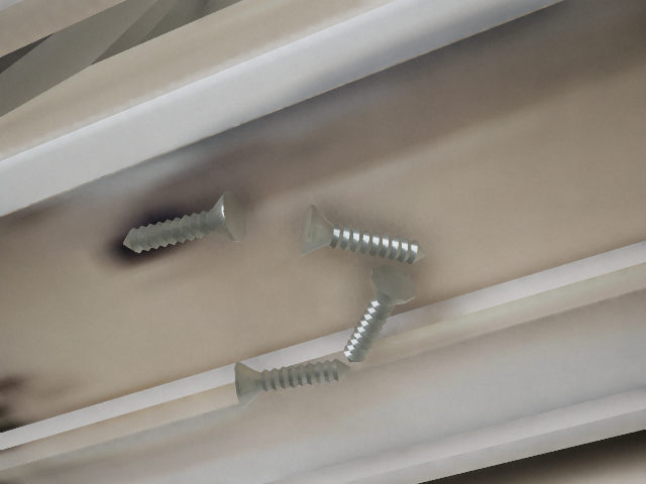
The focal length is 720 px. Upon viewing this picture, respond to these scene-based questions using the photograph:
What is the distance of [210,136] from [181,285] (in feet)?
0.09

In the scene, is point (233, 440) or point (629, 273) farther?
point (233, 440)

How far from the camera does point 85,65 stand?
152 mm

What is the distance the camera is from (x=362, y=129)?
104mm

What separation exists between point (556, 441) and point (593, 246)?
0.04 meters

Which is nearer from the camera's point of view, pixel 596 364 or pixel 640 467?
pixel 596 364

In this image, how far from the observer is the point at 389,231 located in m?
0.11

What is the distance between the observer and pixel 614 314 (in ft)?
0.39

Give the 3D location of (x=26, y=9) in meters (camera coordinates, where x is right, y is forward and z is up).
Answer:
(-0.039, 0.094, 0.030)

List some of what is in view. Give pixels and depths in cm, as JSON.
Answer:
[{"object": "silver screw", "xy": [246, 375], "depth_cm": 11.9}]

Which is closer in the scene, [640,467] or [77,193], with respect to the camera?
[77,193]

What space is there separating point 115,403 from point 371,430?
48 mm

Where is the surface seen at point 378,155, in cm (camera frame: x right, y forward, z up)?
(0.8, 10.6, 1.3)

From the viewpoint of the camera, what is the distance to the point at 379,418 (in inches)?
5.25

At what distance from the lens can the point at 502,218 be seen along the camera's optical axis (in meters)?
0.11

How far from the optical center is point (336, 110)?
0.10 m

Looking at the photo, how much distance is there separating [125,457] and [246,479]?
24mm

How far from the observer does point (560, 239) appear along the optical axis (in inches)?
4.40
